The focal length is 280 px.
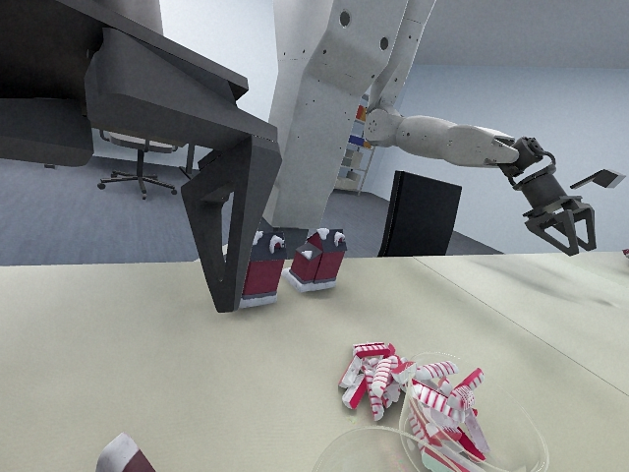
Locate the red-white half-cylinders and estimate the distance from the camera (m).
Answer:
(346, 377), 0.331 m

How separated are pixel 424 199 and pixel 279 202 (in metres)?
0.887

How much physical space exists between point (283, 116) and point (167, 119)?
2.194ft

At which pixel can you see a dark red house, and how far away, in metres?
(307, 265), 0.477 metres

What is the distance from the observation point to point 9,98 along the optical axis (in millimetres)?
98

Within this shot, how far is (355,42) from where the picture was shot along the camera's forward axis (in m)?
0.603

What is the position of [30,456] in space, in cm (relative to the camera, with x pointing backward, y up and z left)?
(-20.1, -15.8, 20.3)

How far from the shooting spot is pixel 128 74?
0.086 meters

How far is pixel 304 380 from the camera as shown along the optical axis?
325mm

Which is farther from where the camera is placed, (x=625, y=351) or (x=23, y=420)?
(x=625, y=351)

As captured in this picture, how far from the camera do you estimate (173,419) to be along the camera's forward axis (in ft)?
0.817

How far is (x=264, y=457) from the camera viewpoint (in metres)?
0.240

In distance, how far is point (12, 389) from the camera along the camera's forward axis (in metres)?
0.237

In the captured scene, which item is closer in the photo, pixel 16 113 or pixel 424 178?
pixel 16 113

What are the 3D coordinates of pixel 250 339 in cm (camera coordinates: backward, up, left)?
(-36.0, -13.4, 8.3)

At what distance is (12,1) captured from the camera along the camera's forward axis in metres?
0.074

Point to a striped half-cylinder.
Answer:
(380, 386)

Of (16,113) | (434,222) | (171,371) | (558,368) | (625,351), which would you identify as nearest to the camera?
(16,113)

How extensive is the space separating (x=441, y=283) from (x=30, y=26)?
0.772m

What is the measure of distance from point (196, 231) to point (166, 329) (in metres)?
0.250
